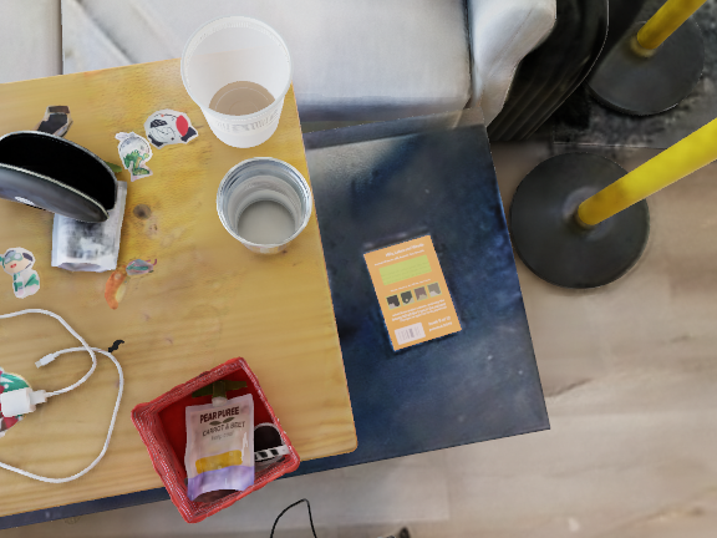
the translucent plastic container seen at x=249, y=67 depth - 2.9 ft.
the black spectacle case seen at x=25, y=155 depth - 2.9 ft.
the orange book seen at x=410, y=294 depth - 4.7 ft.
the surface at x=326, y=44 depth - 5.1 ft.
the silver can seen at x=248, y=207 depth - 3.0 ft.
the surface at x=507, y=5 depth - 4.8 ft.
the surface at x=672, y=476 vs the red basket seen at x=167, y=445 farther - The surface at x=672, y=476.
